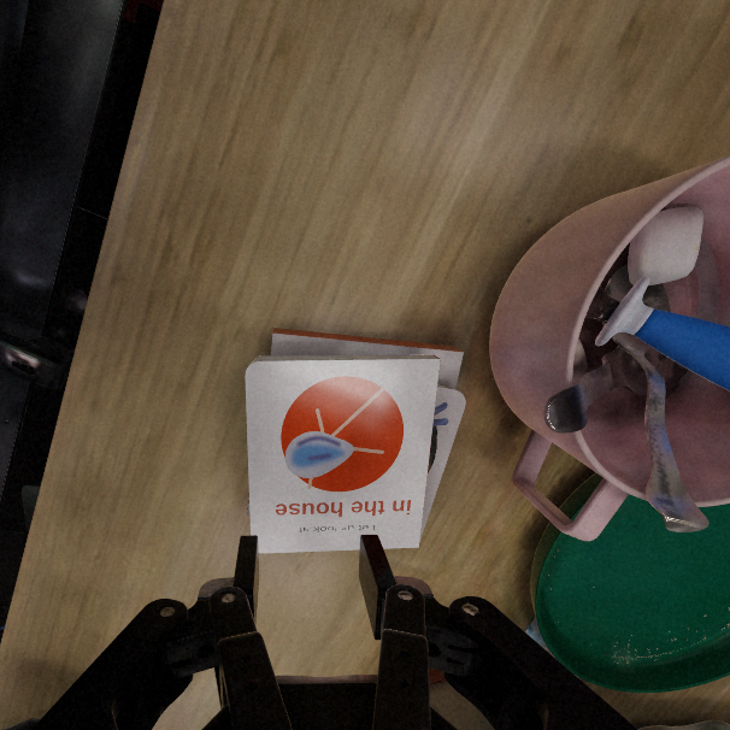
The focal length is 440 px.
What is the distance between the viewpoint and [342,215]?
236 mm

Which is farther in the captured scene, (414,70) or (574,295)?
(414,70)

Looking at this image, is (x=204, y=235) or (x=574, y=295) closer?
(x=574, y=295)

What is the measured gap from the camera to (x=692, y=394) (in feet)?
0.867

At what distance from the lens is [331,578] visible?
0.879ft

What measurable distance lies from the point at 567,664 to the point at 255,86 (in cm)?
37.8

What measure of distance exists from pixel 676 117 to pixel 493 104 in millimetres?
87

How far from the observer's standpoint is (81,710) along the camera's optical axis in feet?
0.255

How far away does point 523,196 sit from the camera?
254 millimetres

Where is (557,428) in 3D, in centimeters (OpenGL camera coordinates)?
(6.0, -2.5, -16.1)

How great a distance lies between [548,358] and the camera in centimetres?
18.7

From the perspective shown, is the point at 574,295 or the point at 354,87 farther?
the point at 354,87

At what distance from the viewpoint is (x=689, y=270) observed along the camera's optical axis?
243 mm

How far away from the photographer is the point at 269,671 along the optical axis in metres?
0.092

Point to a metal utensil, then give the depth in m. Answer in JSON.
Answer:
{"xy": [658, 489], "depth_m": 0.191}

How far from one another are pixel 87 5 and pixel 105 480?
249 mm

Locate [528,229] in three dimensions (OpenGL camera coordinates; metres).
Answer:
(0.074, 0.060, -0.258)

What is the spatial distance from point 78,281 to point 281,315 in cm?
77.1
